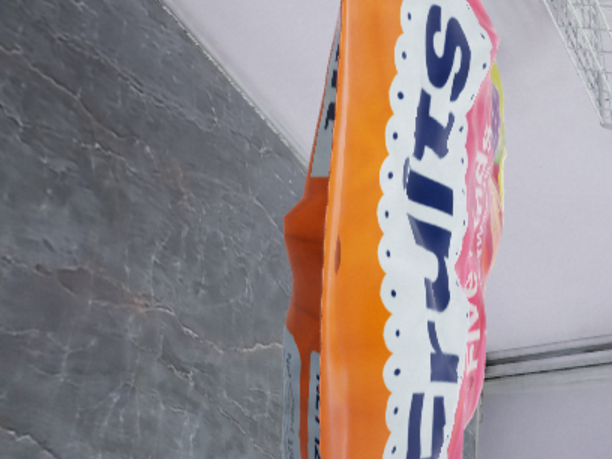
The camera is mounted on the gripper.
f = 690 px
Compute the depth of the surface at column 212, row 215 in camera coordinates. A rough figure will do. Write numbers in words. Forty-eight centimetres
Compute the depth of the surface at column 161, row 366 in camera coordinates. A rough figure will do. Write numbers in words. Forty-two centimetres
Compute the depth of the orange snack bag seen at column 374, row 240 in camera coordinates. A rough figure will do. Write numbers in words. Nine centimetres
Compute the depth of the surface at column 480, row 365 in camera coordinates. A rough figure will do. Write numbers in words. Fourteen centimetres
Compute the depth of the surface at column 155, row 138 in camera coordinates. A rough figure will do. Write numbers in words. Forty-six centimetres
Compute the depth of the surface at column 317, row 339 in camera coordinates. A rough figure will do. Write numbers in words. Nine centimetres
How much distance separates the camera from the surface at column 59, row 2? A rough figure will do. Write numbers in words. Forty-two centimetres
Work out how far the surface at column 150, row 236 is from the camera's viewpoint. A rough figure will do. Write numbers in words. Forty-three centimetres
